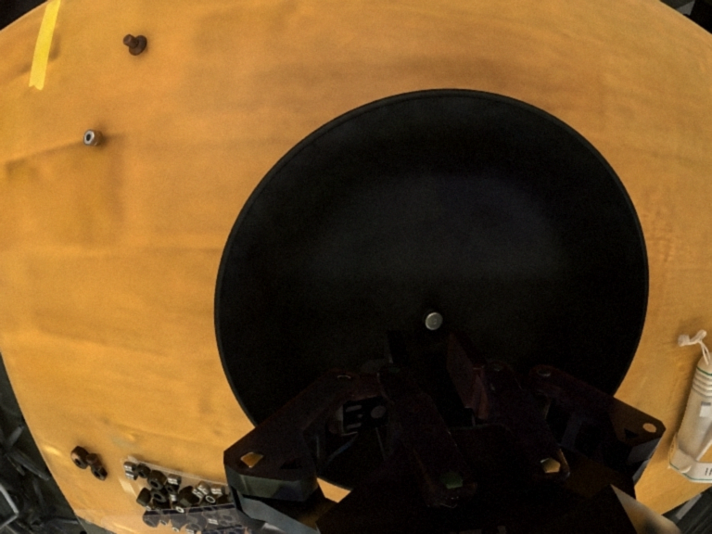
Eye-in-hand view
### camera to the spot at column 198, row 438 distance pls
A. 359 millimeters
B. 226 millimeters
B

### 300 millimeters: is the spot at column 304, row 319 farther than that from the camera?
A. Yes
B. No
B

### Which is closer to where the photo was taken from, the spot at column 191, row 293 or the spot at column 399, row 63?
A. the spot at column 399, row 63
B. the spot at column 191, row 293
A

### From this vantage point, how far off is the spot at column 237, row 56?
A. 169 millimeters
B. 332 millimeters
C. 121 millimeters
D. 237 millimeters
A

